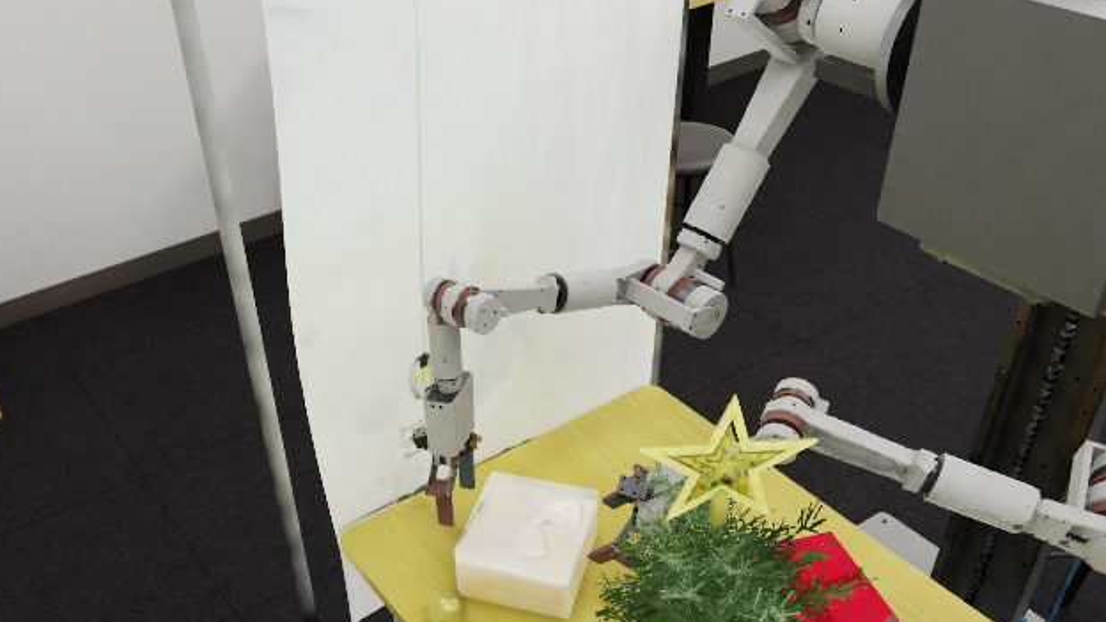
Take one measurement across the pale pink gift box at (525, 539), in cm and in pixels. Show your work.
True size ≈ 18.0 cm
Edges: (511, 605), (539, 480)
Apparent size = √((539 - 511)² + (605 - 480)²) = 128 px
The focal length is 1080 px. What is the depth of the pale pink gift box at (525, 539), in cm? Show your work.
Distance from the camera = focal length × true size / apparent size = 1080 × 18.0 / 128 = 151.9 cm
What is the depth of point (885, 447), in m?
1.14
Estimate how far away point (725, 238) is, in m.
1.43
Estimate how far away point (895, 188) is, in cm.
121.6
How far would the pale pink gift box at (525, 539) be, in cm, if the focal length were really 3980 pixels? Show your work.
Distance from the camera = focal length × true size / apparent size = 3980 × 18.0 / 128 = 559.7 cm
